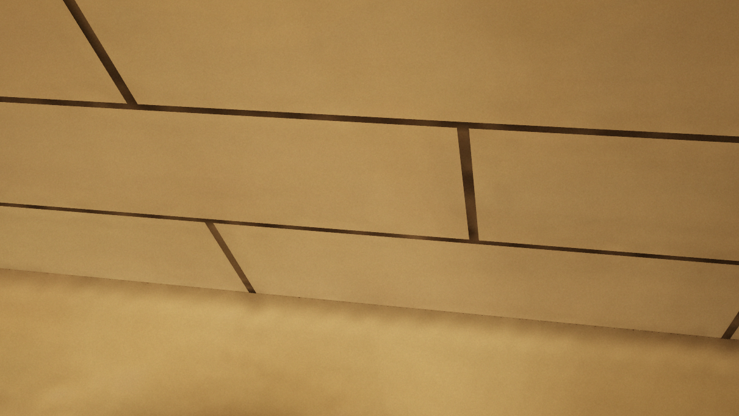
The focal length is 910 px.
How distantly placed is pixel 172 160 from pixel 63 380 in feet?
0.240

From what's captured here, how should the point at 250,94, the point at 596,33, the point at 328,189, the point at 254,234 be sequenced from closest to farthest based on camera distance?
the point at 596,33 → the point at 250,94 → the point at 328,189 → the point at 254,234

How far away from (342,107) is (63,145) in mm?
53

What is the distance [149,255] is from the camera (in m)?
0.190

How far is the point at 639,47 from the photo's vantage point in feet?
0.351

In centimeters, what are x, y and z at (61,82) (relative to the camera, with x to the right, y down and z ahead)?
(-4.5, -1.9, 13.4)

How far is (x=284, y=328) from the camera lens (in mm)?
196

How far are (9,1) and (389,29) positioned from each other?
5.0cm

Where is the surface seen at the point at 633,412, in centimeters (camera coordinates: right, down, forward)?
(5.2, 4.0, 17.8)

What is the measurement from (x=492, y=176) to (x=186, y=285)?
91 mm

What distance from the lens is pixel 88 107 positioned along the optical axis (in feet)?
0.457

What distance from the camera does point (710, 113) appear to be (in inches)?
4.57

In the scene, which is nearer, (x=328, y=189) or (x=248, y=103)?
(x=248, y=103)

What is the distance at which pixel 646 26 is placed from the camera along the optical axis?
103 millimetres

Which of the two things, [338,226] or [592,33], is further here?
[338,226]

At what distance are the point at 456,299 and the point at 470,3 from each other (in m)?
0.092

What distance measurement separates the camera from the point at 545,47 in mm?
110

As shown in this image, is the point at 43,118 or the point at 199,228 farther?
the point at 199,228

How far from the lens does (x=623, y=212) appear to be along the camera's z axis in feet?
0.468

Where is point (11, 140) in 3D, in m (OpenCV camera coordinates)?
(-0.060, -0.011, 0.153)

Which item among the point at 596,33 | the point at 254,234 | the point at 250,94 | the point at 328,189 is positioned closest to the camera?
the point at 596,33

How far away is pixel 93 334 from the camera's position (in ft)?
0.661

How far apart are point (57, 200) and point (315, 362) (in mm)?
62
